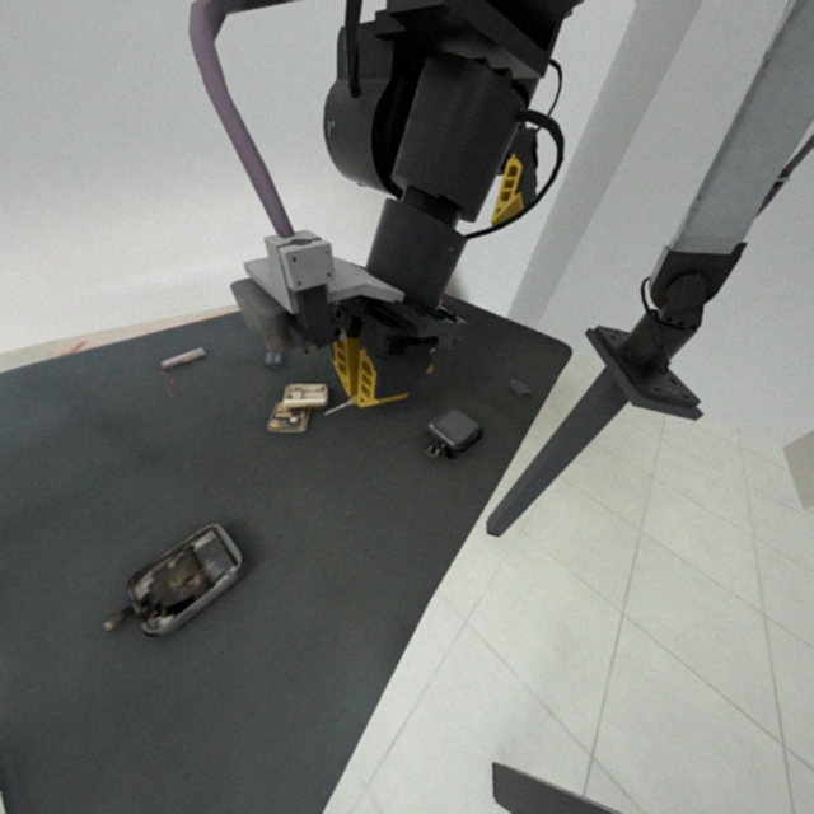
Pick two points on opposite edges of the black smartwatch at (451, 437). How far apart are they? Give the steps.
Actual size: about 4.1 cm
Edge pixels: (436, 418), (464, 452)
Size in the image = sqrt((464 - 436)^2 + (452 - 418)^2) = 44 px
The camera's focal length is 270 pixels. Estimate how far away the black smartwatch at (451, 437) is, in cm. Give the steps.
Depth = focal length * actual size / size in the image = 270 * 4.1 / 44 = 25.2 cm
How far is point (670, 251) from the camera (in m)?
0.32
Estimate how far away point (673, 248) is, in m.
0.32
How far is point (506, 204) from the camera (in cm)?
31.5
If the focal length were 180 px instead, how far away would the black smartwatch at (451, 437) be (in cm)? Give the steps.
Depth = focal length * actual size / size in the image = 180 * 4.1 / 44 = 16.8 cm
